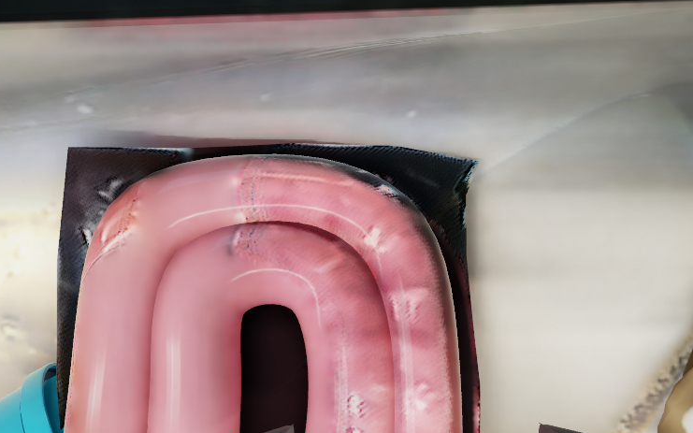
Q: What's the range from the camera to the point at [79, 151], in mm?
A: 253
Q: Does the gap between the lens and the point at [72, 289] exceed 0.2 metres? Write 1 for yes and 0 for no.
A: 1
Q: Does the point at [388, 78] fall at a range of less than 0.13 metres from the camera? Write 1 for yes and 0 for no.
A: 0
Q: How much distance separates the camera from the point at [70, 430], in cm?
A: 23.3
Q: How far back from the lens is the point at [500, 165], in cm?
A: 27.3
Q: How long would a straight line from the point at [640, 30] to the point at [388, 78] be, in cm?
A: 7.4
